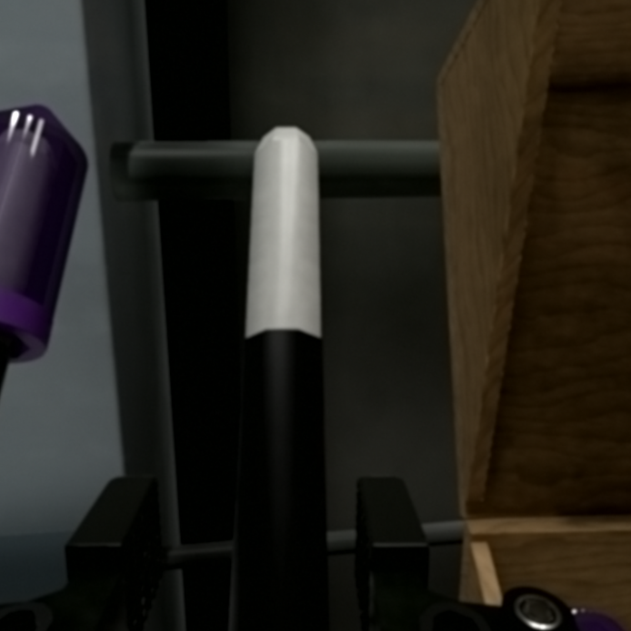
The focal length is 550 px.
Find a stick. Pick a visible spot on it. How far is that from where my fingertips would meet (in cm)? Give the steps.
Where the fingertips would meet: at (256, 539), depth: about 8.7 cm
Stick: at (281, 340), depth: about 10.6 cm
Ahead = object depth - fingertip depth = 10.6 - 8.7 = 1.9 cm
Right of the fingertips: about 0.3 cm
Down from the fingertips: about -3.0 cm
Distance = sqrt(ahead^2 + right^2 + down^2) = sqrt(1.9^2 + 0.3^2 + (-3.0)^2) = 3.6 cm
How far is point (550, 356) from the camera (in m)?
0.177
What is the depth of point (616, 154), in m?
0.188
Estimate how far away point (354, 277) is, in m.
0.546
